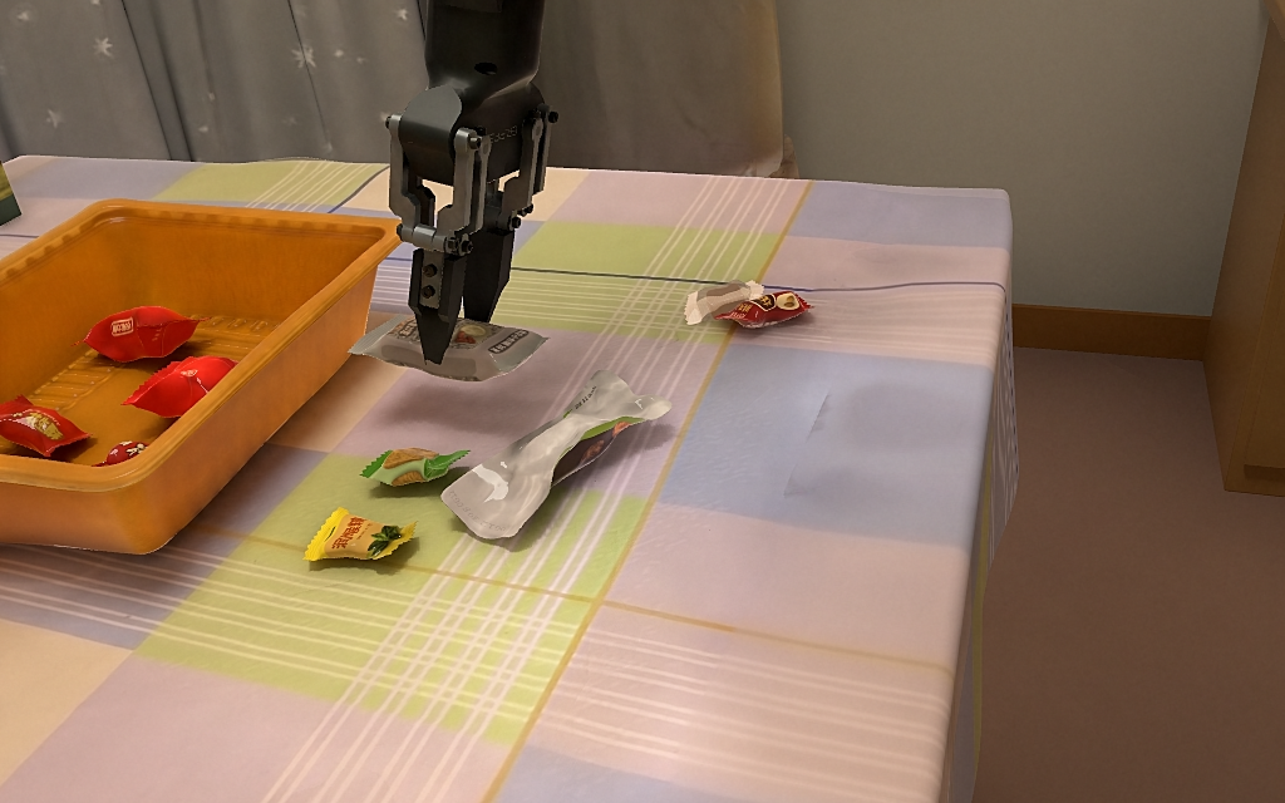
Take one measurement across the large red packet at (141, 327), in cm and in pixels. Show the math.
True span ~ 2.8 cm
Endpoints: (139, 307), (145, 357)
Span in the image = sqrt((145 - 139)**2 + (357 - 307)**2) = 50 px
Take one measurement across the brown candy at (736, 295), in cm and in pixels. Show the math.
True span ~ 4.5 cm
Endpoints: (685, 310), (764, 288)
Span in the image = sqrt((764 - 685)**2 + (310 - 288)**2) = 82 px
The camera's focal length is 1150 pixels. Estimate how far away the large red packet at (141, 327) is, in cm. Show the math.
Distance = focal length * true span / span in the image = 1150 * 2.8 / 50 = 64.4 cm
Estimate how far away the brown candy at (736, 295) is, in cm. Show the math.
Distance = focal length * true span / span in the image = 1150 * 4.5 / 82 = 63.1 cm
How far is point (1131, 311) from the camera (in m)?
1.967
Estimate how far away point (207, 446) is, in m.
0.508
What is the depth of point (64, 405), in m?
0.600
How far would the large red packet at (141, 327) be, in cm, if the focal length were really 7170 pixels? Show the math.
Distance = focal length * true span / span in the image = 7170 * 2.8 / 50 = 401.5 cm
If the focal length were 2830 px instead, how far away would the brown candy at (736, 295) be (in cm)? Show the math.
Distance = focal length * true span / span in the image = 2830 * 4.5 / 82 = 155.3 cm
